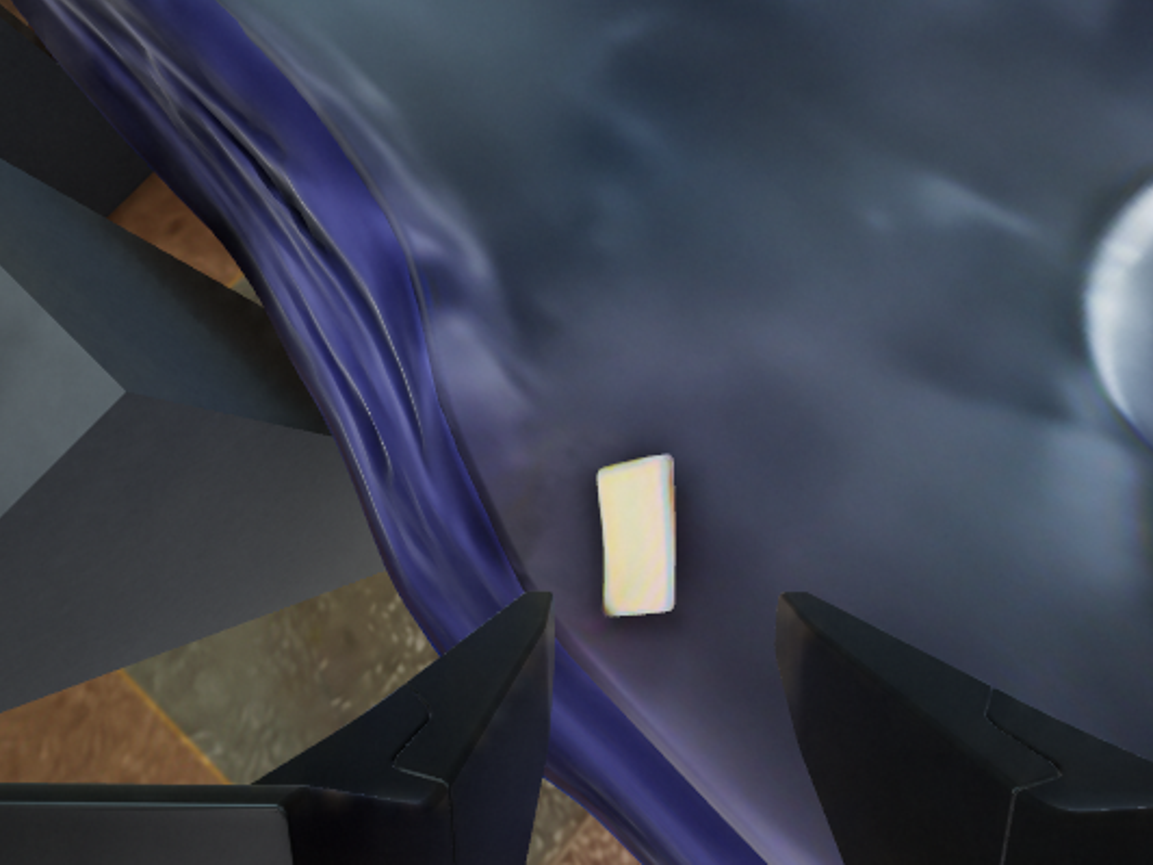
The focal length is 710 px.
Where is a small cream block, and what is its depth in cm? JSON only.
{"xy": [646, 560], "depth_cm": 15.0}
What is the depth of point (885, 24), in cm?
16.5
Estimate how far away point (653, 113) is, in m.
0.16
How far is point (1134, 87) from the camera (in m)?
0.16
